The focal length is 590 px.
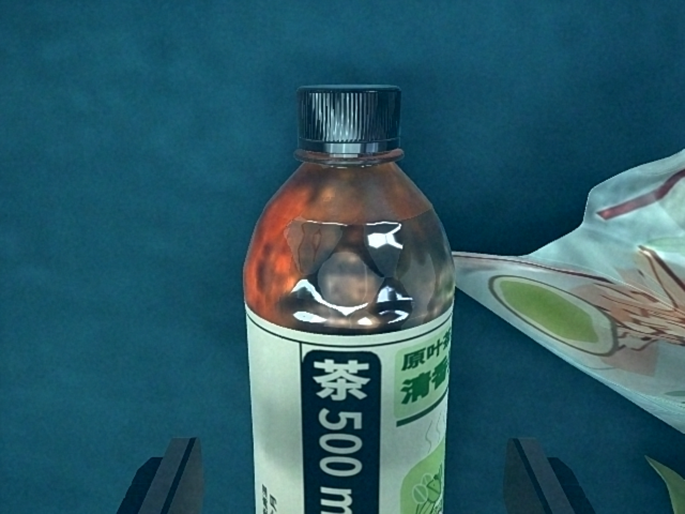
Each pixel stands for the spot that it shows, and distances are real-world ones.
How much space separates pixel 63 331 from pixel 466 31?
0.601ft

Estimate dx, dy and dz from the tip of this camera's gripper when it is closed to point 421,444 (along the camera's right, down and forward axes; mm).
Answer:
(20, 0, 5)

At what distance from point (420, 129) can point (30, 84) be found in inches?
5.21

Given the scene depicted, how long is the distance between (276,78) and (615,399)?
0.182 m

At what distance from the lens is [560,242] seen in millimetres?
172

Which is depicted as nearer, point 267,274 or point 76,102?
point 267,274

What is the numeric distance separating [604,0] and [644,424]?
16.5cm

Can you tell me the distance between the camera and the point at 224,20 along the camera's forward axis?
0.194 metres

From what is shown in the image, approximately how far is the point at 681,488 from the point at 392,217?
18.5 centimetres

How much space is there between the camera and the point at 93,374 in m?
0.235

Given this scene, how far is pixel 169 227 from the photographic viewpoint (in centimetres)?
21.6

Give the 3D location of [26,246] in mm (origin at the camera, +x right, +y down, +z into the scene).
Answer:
(-116, -4, 217)

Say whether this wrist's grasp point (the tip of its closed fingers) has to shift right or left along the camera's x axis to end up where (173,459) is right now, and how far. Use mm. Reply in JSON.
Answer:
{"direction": "left", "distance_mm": 46}

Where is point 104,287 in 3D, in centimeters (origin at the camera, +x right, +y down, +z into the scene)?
(-8.9, 1.1, 22.3)

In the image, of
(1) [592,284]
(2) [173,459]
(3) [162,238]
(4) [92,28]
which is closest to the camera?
(2) [173,459]

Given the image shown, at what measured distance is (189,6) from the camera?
0.192 metres

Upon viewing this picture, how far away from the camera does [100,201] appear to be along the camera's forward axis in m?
0.212

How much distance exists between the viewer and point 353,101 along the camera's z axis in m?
0.156

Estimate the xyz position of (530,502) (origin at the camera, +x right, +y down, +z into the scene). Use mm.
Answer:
(46, 60, 144)

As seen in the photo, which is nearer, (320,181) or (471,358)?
(320,181)

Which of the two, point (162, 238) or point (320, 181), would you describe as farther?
point (162, 238)

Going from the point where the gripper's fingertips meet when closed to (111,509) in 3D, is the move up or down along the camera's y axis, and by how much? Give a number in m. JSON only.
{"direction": "down", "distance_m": 0.052}

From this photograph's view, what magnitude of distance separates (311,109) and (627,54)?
0.372 feet

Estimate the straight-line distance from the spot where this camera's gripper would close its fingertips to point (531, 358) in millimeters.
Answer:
96

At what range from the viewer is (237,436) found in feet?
0.802

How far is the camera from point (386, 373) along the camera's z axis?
0.163 m

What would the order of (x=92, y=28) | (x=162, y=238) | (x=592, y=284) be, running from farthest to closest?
(x=162, y=238)
(x=92, y=28)
(x=592, y=284)
